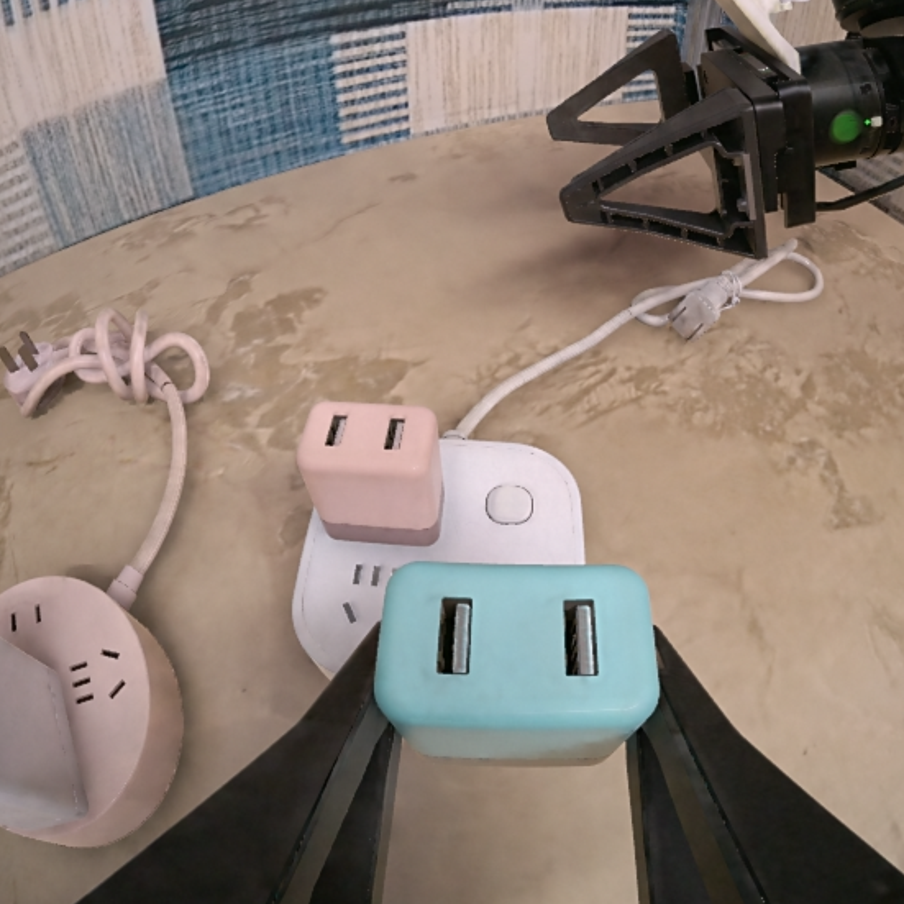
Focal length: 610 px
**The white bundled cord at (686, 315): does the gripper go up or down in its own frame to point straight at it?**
down

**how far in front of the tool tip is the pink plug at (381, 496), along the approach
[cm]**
7.1 cm

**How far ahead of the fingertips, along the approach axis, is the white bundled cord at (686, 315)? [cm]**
22.9 cm

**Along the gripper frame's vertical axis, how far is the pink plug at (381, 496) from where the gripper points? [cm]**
down: 1.8 cm

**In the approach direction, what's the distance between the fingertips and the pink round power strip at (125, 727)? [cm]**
0.6 cm

